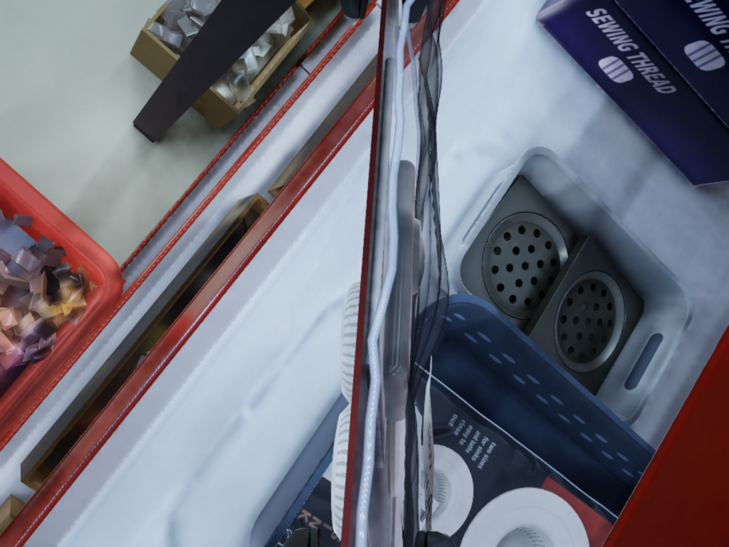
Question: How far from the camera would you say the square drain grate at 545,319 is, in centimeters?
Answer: About 56.5 centimeters

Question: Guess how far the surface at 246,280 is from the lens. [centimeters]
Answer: About 50.3 centimeters

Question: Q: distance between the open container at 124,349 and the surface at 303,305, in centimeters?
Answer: About 29.9 centimeters

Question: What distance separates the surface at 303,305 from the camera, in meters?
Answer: About 0.519 meters

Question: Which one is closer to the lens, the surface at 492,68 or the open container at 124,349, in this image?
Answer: The surface at 492,68

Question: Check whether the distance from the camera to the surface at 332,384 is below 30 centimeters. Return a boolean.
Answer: False

